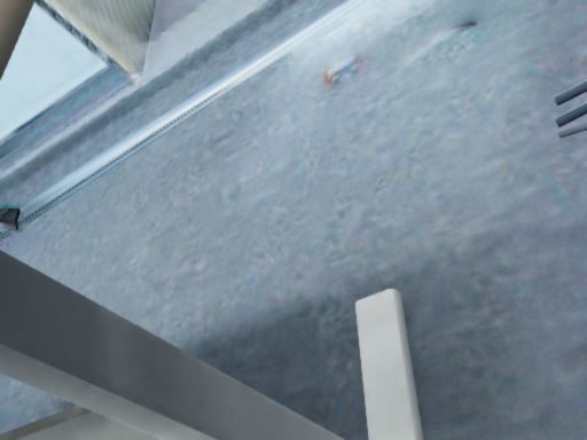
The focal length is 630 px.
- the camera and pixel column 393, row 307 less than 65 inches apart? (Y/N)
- Y
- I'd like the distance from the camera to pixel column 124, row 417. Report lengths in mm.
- 404 millimetres
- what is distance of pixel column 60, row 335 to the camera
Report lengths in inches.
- 14.3 inches
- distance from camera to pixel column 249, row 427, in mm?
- 476 millimetres
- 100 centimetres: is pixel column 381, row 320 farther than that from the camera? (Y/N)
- N
